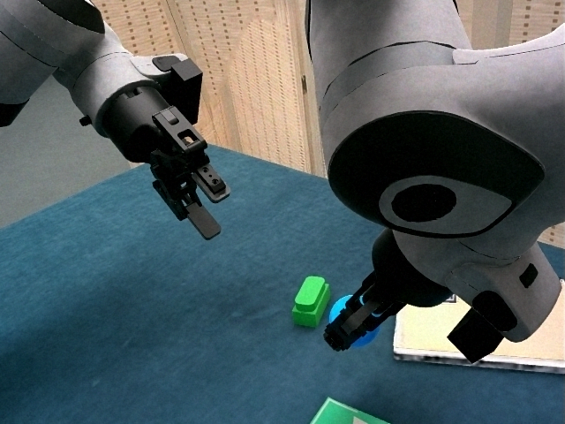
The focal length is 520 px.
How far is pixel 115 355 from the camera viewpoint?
2.258 ft

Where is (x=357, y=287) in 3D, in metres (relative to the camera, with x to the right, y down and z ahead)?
(0.108, 0.108, 0.743)

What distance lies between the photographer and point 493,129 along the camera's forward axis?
9.90 inches

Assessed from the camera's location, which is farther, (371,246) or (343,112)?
(371,246)

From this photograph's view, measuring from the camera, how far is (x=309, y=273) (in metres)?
0.787

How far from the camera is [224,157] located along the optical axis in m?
1.210

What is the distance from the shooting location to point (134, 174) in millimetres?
1194

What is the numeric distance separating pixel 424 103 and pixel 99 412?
54.1cm

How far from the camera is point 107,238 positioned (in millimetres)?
959

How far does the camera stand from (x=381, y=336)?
25.80 inches

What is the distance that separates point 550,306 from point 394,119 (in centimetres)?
20.9

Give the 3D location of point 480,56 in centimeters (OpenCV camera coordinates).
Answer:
(9.9, -7.8, 26.0)

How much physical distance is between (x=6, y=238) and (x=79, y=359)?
1.446 feet

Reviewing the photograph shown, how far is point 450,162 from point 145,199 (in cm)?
90.7

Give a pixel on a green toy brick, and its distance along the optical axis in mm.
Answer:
(305, 302), 676 mm

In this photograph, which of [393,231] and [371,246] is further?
[371,246]

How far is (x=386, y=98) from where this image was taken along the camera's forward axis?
0.251 metres

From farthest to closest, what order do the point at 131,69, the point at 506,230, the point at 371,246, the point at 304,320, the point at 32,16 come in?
the point at 371,246 → the point at 304,320 → the point at 131,69 → the point at 32,16 → the point at 506,230
